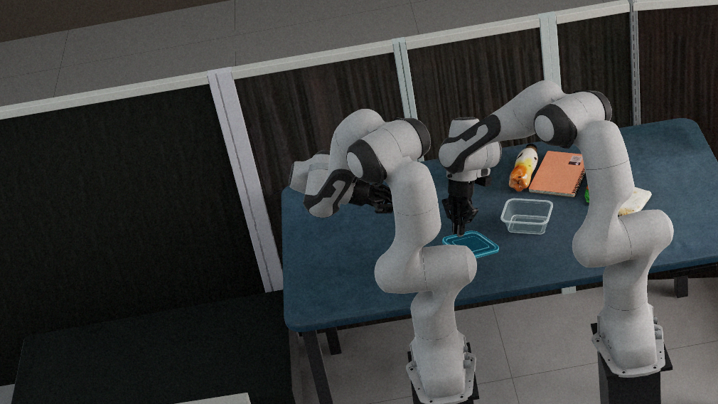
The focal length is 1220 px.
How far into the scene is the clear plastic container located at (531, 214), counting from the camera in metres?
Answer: approximately 3.71 m
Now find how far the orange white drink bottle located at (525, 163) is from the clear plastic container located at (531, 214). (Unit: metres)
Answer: approximately 0.20 m
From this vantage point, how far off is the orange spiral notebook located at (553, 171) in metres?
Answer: approximately 3.86 m
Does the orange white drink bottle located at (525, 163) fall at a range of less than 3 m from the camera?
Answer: no
